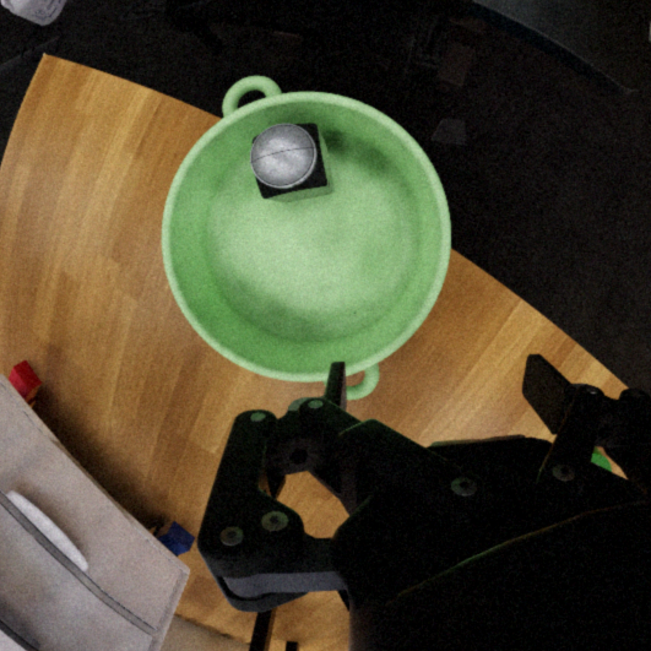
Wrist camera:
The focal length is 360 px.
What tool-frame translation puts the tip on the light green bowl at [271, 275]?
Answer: Left by 0.095 m / up by 0.031 m / forward by 0.070 m.
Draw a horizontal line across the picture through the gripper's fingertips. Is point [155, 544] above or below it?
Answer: Below.
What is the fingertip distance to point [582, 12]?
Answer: 0.301 m.
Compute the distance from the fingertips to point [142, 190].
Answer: 0.230 m.
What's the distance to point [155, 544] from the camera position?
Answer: 0.247 m.
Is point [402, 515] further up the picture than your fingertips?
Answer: No.
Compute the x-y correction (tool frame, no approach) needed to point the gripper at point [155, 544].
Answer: Left by 0.223 m / down by 0.195 m.
